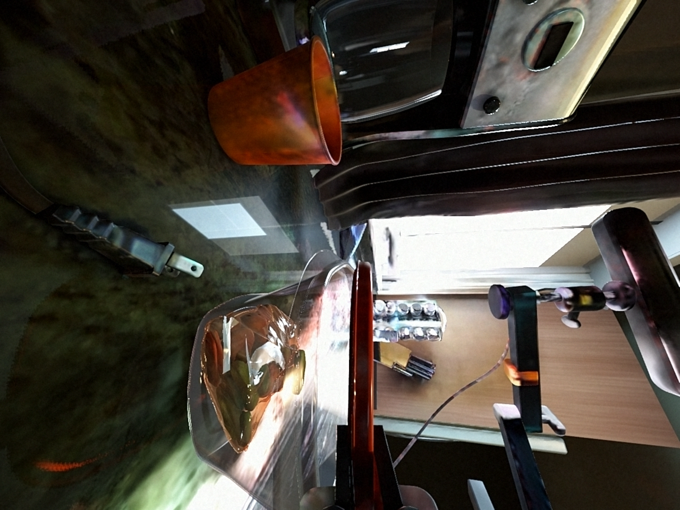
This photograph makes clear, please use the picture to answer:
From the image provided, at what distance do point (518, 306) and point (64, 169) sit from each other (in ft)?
1.12

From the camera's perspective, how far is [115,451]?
0.331 feet

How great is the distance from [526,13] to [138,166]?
12.83 inches

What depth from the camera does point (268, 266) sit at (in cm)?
23.4

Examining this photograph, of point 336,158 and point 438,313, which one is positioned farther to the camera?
point 438,313

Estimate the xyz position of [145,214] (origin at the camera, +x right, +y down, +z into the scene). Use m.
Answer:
(-0.100, -0.021, 0.117)

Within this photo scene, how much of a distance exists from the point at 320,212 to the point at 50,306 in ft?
1.18

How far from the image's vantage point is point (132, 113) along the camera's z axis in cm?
11.3

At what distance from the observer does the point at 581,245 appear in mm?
1088

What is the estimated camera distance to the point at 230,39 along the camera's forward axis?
0.19m

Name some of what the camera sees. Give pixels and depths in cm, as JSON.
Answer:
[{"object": "lunchbox lid", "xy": [363, 475], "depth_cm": 9.2}, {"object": "clear packet", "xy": [217, 396], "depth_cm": 12.7}, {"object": "orange cup", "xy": [278, 118], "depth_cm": 14.6}, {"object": "power cable", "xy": [128, 252], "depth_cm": 9.3}]

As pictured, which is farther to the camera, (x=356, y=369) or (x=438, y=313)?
(x=438, y=313)

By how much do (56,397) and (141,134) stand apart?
4.68 inches

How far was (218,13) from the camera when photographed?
175 millimetres

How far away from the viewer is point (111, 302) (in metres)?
0.10

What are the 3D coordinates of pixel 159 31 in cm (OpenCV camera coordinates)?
(-10.2, -12.6, 12.8)

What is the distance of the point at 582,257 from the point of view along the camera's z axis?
1.18 m

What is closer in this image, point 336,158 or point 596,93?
point 336,158
